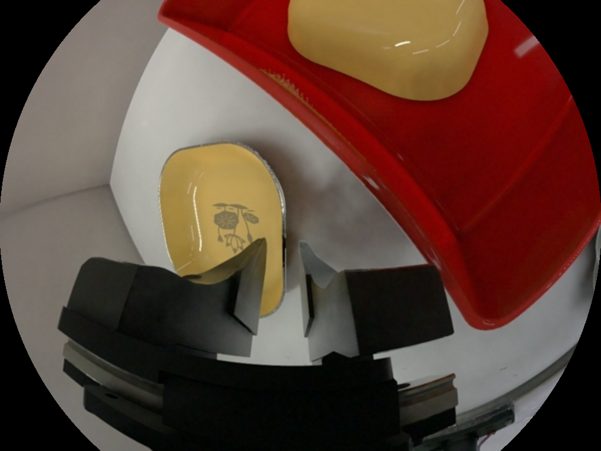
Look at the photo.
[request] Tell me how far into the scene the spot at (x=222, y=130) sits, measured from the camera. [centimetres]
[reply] 16.4 cm.
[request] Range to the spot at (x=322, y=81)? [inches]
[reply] 4.7 in.
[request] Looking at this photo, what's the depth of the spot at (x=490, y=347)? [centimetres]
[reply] 11.6 cm.
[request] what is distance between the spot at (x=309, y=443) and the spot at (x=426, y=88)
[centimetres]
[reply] 14.6 cm.
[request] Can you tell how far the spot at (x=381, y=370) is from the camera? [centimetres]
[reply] 1.9 cm.
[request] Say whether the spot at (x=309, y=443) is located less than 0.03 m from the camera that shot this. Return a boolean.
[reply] True
